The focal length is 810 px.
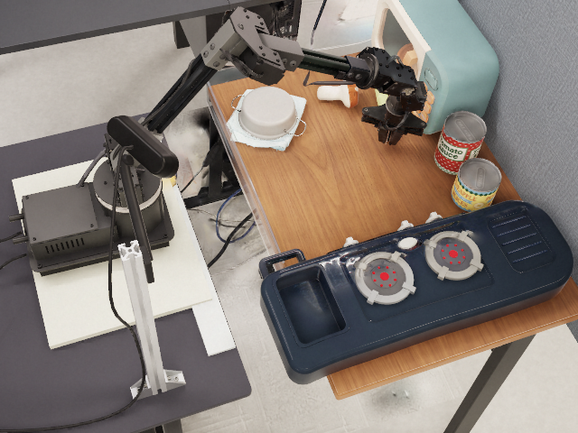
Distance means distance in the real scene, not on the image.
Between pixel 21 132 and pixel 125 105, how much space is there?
0.29 metres

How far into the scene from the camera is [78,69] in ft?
7.66

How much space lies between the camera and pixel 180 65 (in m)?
2.36

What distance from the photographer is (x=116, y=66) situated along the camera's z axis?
92.44 inches

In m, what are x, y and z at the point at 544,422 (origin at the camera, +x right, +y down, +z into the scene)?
(0.566, 0.458, 1.801)

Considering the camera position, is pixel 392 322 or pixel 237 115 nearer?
pixel 392 322

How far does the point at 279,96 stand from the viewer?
52.77 inches

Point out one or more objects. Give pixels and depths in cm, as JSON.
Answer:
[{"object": "light blue cloth", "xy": [233, 124], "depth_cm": 134.4}, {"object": "red tomato sauce can", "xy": [448, 153], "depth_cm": 128.3}, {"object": "silver pot", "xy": [275, 116], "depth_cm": 131.4}, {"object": "dark blue toy stove", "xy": [347, 320], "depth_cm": 110.5}]

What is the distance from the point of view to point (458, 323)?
44.58 inches

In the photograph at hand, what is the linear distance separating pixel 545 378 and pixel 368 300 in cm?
91.6

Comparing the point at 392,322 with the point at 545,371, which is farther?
the point at 545,371

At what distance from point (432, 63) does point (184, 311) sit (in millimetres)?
533

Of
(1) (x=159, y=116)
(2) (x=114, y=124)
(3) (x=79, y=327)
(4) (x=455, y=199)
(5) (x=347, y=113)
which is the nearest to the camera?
(2) (x=114, y=124)

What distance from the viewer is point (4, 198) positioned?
49.37 inches

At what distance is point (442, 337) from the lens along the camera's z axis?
115.0cm

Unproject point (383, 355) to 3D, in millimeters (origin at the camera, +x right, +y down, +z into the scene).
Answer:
(131, 194, 1127)

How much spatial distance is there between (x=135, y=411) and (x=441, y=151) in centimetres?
61.7

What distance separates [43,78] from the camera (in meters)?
2.31
